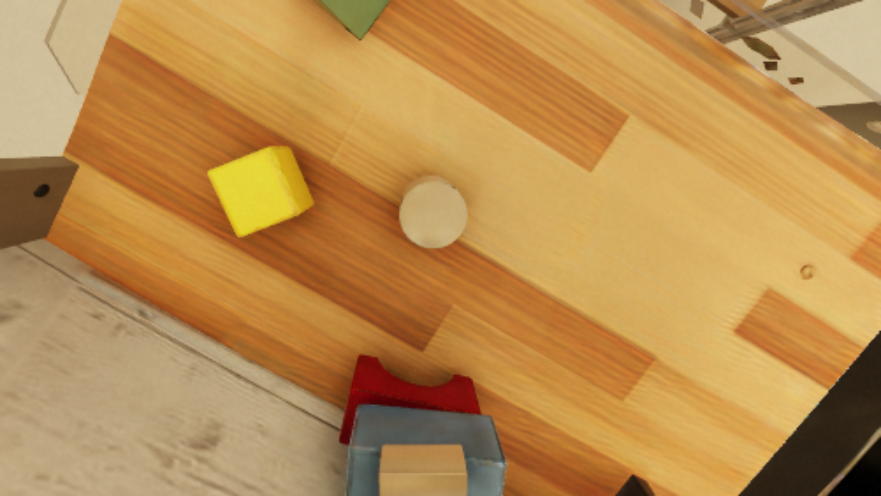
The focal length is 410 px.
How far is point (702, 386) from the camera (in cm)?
21.0
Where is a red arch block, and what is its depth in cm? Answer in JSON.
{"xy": [373, 389], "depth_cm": 18.0}
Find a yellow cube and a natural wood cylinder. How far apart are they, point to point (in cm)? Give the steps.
Yellow cube: at (276, 182), depth ≈ 16.2 cm
Natural wood cylinder: at (428, 222), depth ≈ 16.5 cm
Gap across the image ≈ 6.3 cm
Depth gap = 16.5 - 16.2 = 0.3 cm
Straight-line distance = √(gap across the image² + depth gap²) = √(6.3² + 0.3²) = 6.3 cm
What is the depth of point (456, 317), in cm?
20.4
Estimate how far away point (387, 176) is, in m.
0.192
